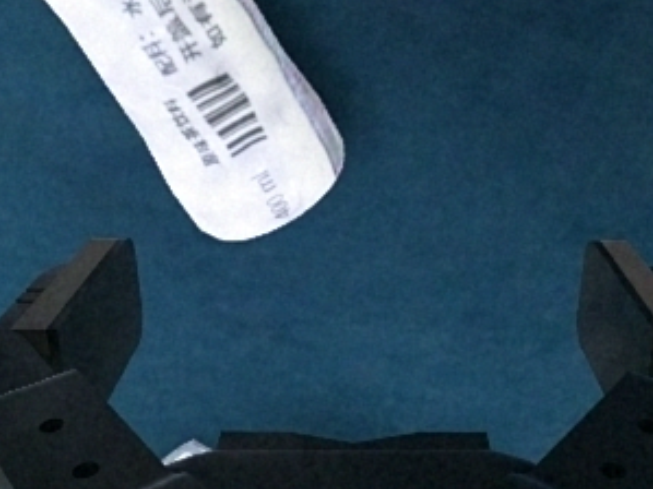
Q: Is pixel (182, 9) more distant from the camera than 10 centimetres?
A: yes
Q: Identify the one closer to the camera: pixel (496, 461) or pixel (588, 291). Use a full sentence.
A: Looking at pixel (496, 461) and pixel (588, 291), the camera sits closer to pixel (496, 461).
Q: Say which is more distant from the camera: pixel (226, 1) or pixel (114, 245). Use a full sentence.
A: Of pixel (226, 1) and pixel (114, 245), the more distant from the viewpoint is pixel (226, 1).
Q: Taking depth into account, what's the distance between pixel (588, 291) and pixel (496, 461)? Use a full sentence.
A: Measured in 3D, the distance from pixel (588, 291) to pixel (496, 461) is 6.7 centimetres.
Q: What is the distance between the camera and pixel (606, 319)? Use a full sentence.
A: From the lens, pixel (606, 319) is about 13.0 centimetres away.
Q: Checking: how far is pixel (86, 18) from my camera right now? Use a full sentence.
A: Looking through the camera, pixel (86, 18) is about 23.4 centimetres away.
